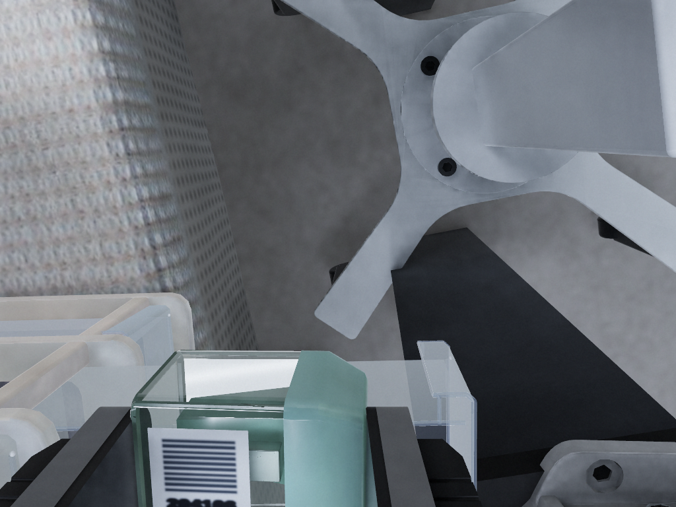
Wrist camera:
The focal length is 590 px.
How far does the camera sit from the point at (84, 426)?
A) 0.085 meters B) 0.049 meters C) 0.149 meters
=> A) 0.085 meters
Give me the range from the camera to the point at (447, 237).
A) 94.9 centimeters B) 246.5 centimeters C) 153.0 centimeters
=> A) 94.9 centimeters
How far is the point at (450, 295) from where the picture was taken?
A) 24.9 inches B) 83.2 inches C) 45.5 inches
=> A) 24.9 inches
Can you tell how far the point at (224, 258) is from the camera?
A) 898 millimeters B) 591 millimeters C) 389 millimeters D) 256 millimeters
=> C) 389 millimeters
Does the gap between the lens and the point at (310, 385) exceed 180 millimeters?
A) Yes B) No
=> B) No
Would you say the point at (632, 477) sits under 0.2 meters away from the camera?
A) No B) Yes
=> A) No
